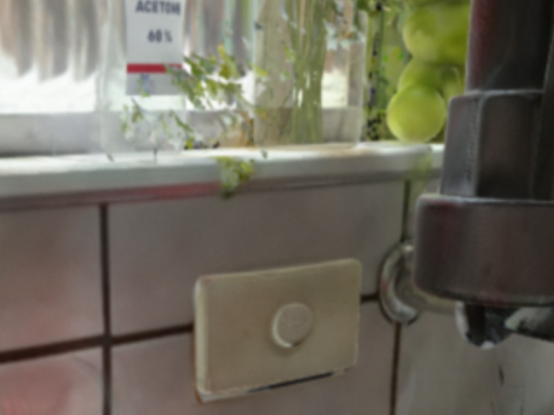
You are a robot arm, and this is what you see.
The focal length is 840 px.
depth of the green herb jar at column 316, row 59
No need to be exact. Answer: 47 centimetres, roughly.
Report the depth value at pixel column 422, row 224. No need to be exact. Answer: The camera is 25 centimetres from pixel column 422, row 224.
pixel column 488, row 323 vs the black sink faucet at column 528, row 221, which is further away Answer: Pixel column 488, row 323.
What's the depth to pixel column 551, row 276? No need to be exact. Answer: Estimated at 23 centimetres.
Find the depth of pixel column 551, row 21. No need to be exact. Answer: The camera is 24 centimetres from pixel column 551, row 21.
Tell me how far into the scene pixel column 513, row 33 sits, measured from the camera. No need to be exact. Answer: I'd say 24 centimetres.
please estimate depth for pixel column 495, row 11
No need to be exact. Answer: 24 centimetres.
